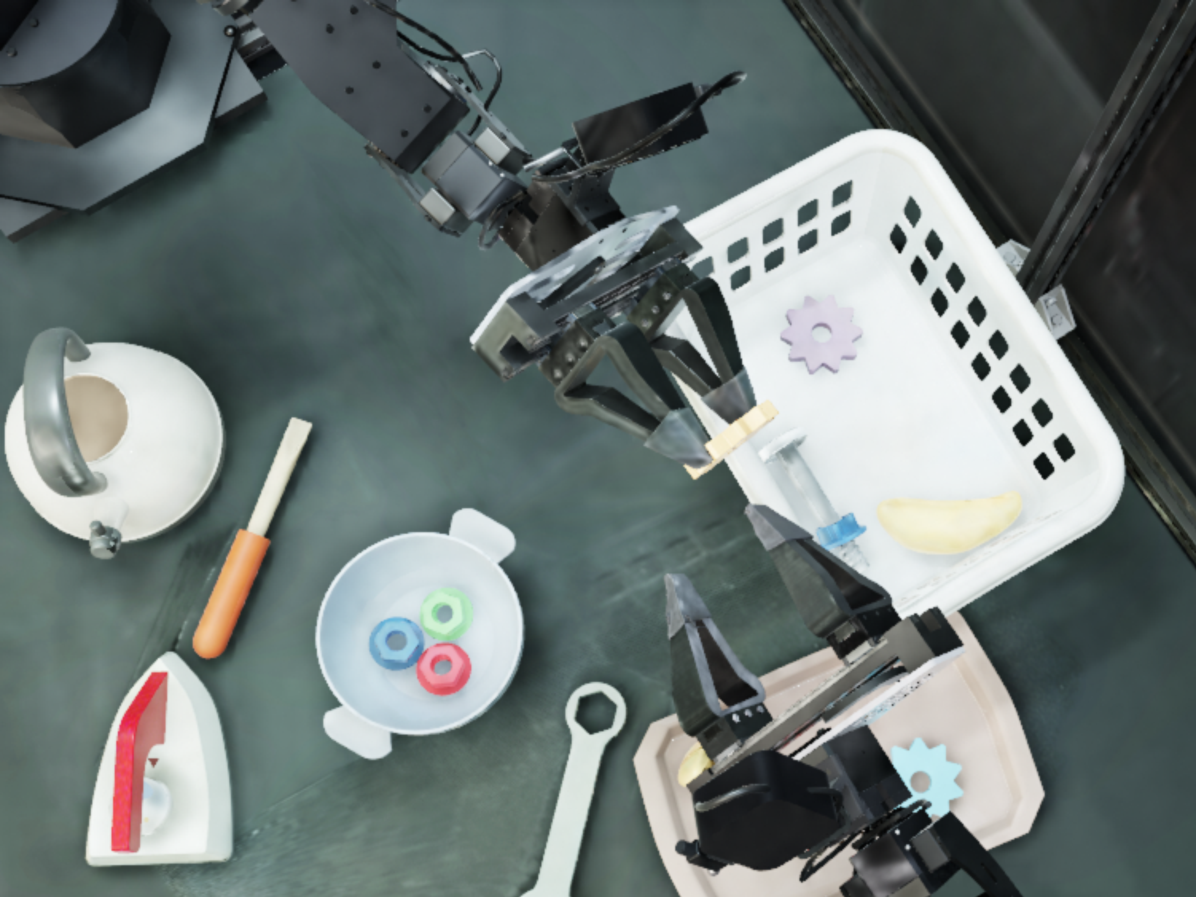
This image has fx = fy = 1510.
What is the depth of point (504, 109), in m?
1.019
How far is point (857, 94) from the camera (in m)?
1.033
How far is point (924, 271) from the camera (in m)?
1.015
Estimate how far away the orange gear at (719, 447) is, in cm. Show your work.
Real size ≈ 5.4 cm
Edges: (688, 472), (773, 405)
Apparent size = sqrt((773 - 688)^2 + (472 - 405)^2) = 108 px
Depth = focal length * real size / apparent size = 1510 * 5.4 / 108 = 75.5 cm
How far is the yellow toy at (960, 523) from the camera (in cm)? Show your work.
Real size ≈ 8.2 cm
Edges: (884, 528), (1014, 520)
Apparent size = sqrt((1014 - 884)^2 + (528 - 520)^2) = 130 px
Depth = focal length * real size / apparent size = 1510 * 8.2 / 130 = 95.2 cm
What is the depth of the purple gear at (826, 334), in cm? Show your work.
Real size ≈ 5.3 cm
Edges: (780, 334), (861, 334)
Apparent size = 861 - 780 = 81 px
Depth = focal length * real size / apparent size = 1510 * 5.3 / 81 = 98.8 cm
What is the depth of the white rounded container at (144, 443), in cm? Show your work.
Real size ≈ 12.2 cm
Edges: (82, 538), (145, 347)
Apparent size = sqrt((145 - 82)^2 + (538 - 347)^2) = 201 px
Depth = focal length * real size / apparent size = 1510 * 12.2 / 201 = 91.7 cm
